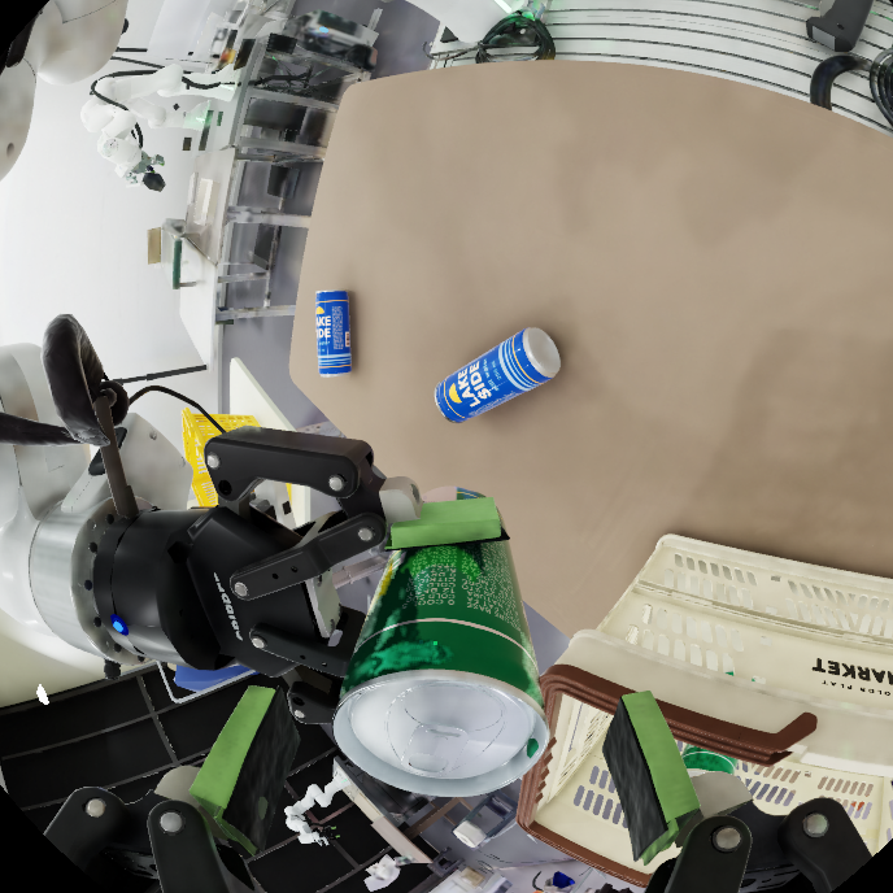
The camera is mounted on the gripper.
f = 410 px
### The blue drink can at (530, 369): still ahead of the fingertips after they advance 100 mm in the direction they face? Reply YES or NO.
YES

### The spot at (820, 606): still ahead of the fingertips after they advance 200 mm in the direction they face? Reply YES or NO.
NO

### The spot at (486, 296): still ahead of the fingertips after they advance 900 mm in the direction they face? Reply YES or NO.
NO

### The spot at (556, 278): still ahead of the fingertips after they advance 700 mm in the direction they face? Reply YES or NO.
NO

### Would you need to slide right to line up with the blue drink can at (530, 369)? Reply YES or NO.
YES

### up/down in my cam frame to face the blue drink can at (530, 369)
Up

### How far left or right should I steer the arm to line up with the spot at (820, 606)?
263 mm right

